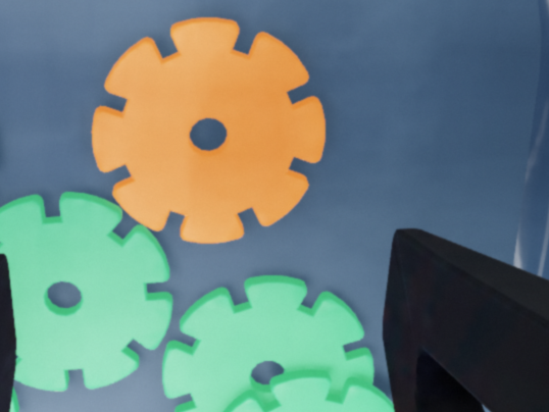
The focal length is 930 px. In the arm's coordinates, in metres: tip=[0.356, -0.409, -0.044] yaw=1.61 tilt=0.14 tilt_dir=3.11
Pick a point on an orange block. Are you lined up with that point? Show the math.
Orange block: pixel (193, 75)
Going straight down, the gripper lands at: (193, 192)
Offset right in the picture ≈ 0.001 m
Offset up in the picture ≈ 0.017 m
Picture right, in the arm's axes = (cos(yaw), sin(yaw)) = (cos(1.61), sin(1.61)) = (-0.039, 0.999)
Picture up, in the arm's axes = (-sin(yaw), cos(yaw)) = (-0.999, -0.039)
Move = offset right × picture right + offset up × picture up = 0.001 × (-0.039, 0.999) + 0.017 × (-0.999, -0.039) = (-0.017, 0.000) m
New position = tip + move = (0.356, -0.409) + (-0.017, 0.000) = (0.339, -0.409) m
Length of the move = √((-0.017)² + 0.000²) = 0.017 m
Lined up (within 0.02 m)? 0.017 < 0.02, so yes
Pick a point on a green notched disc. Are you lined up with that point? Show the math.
Green notched disc: pixel (241, 327)
Going straight down, the gripper lands at: (193, 192)
Offset right in the picture ≈ 0.008 m
Offset up in the picture ≈ -0.022 m
Picture right, in the arm's axes = (cos(yaw), sin(yaw)) = (cos(1.61), sin(1.61)) = (-0.039, 0.999)
Picture up, in the arm's axes = (-sin(yaw), cos(yaw)) = (-0.999, -0.039)
Move = offset right × picture right + offset up × picture up = 0.008 × (-0.039, 0.999) + (-0.022) × (-0.999, -0.039) = (0.022, 0.009) m
New position = tip + move = (0.356, -0.409) + (0.022, 0.009) = (0.378, -0.400) m
Length of the move = √(0.022² + 0.009²) = 0.024 m
Lined up (within 0.02 m)? 0.024 ≥ 0.02, so no
